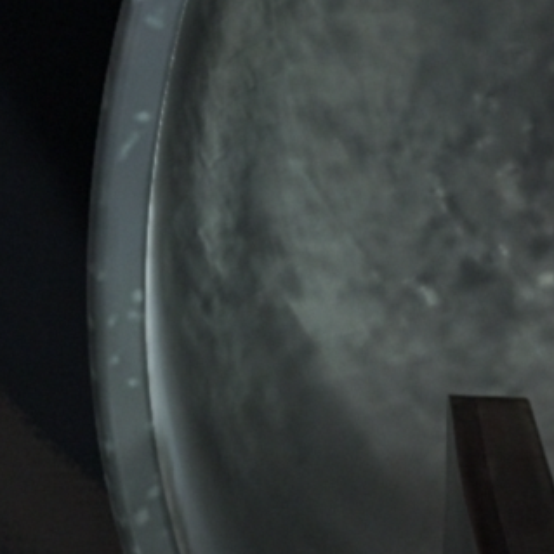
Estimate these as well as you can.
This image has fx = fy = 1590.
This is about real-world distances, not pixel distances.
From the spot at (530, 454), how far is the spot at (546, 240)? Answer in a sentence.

Taking depth into account, the spot at (530, 454) and the spot at (546, 240) are 141 mm apart.

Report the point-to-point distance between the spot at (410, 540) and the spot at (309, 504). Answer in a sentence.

The segment joining the spot at (410, 540) and the spot at (309, 504) has a length of 25 mm.

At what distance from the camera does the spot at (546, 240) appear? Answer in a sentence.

The distance from the camera to the spot at (546, 240) comes out to 269 mm.

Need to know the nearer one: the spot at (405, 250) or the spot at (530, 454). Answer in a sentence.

The spot at (405, 250) and the spot at (530, 454) differ in depth, and the closer of them is the spot at (530, 454).

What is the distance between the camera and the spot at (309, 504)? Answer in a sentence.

The spot at (309, 504) has a depth from the camera of 261 mm.

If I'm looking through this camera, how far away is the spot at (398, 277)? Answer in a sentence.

Measured from the camera, the spot at (398, 277) is 260 mm away.

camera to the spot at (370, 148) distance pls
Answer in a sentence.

From the viewpoint of this photo, the spot at (370, 148) is 250 mm away.

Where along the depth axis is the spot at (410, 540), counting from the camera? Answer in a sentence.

Looking through the camera, the spot at (410, 540) is about 276 mm away.

